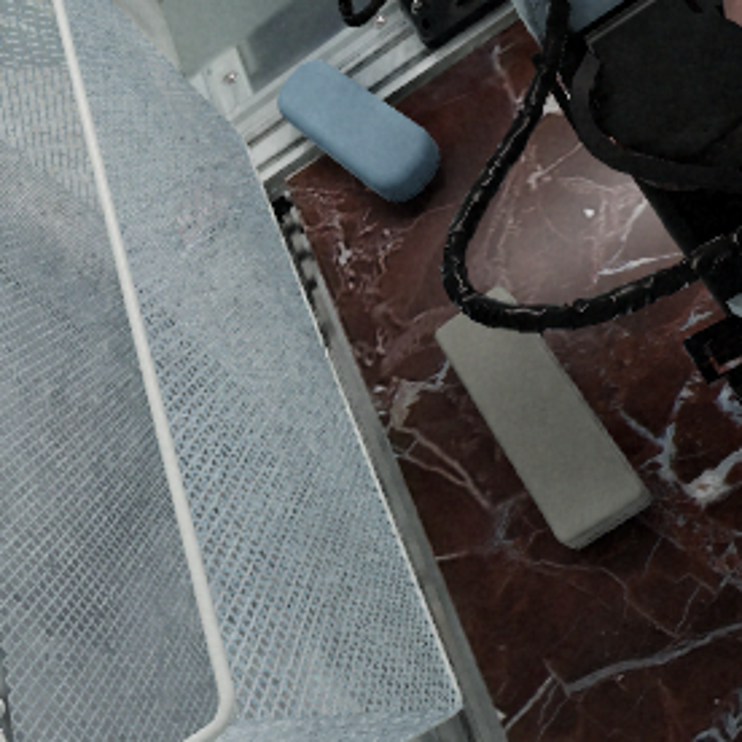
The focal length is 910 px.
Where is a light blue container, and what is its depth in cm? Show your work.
Position in the image: (399, 173)
Edges: (336, 158), (381, 100)
Size in pixels = √((381 − 336)² + (158 − 100)²) = 73 px
Real size ≈ 5.7 cm
Distance from the camera = focal length × real size ÷ size in pixels = 910 × 5.7 ÷ 73 = 71.1 cm
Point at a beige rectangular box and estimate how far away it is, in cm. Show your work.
Position in the image: (587, 493)
Edges: (500, 443), (580, 393)
Size in pixels = √((580 − 500)² + (443 − 393)²) = 94 px
Real size ≈ 5.8 cm
Distance from the camera = focal length × real size ÷ size in pixels = 910 × 5.8 ÷ 94 = 56.1 cm
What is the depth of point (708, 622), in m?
0.51
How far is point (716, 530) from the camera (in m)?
0.52
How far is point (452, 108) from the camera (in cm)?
70.7
